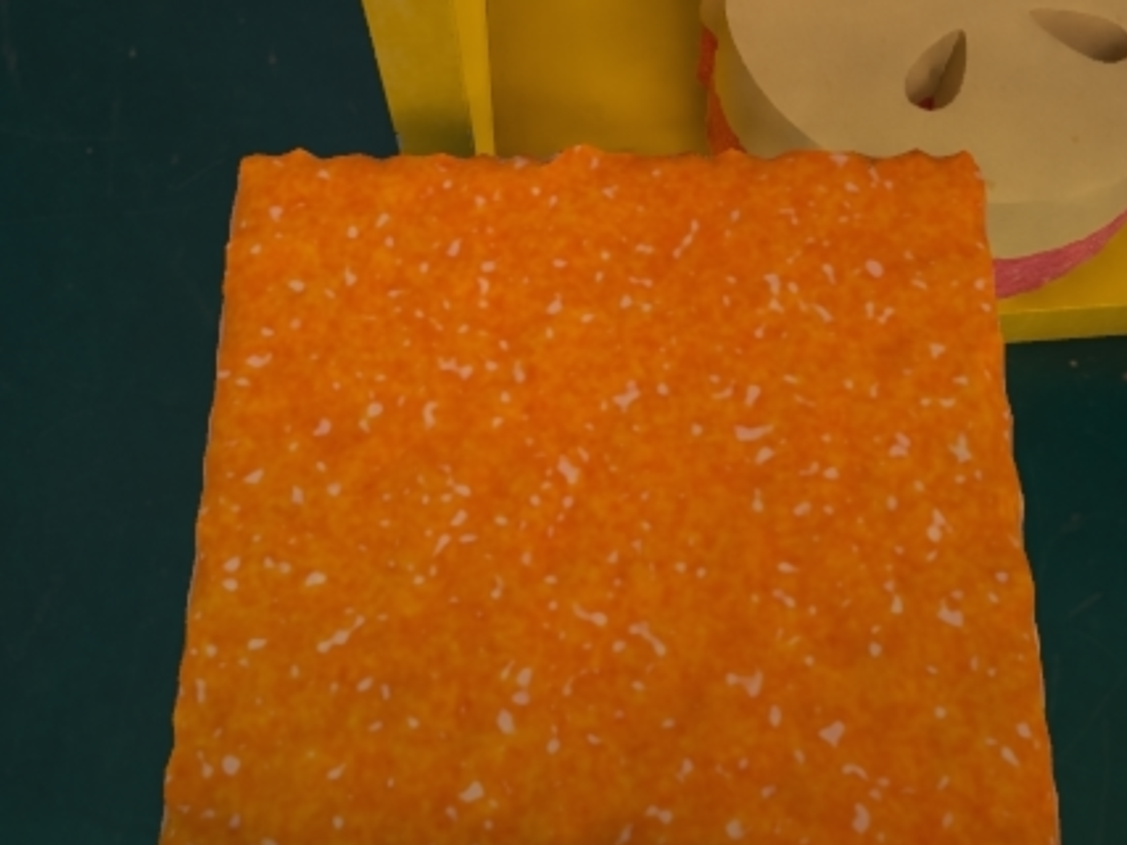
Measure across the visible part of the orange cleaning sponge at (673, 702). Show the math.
Real span ≈ 6.7 cm
Opposite edges: (176, 702), (1045, 702)
Span in pixels = 1045 − 176 = 869 px
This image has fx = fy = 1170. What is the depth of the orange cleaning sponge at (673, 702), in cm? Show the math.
Distance = focal length × real span / span in pixels = 1170 × 6.7 / 869 = 9.0 cm
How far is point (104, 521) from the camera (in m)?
0.24
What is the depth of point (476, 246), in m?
0.10
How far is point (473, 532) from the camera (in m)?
0.10
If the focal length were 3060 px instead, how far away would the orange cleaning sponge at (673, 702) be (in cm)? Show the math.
Distance = focal length × real span / span in pixels = 3060 × 6.7 / 869 = 23.6 cm
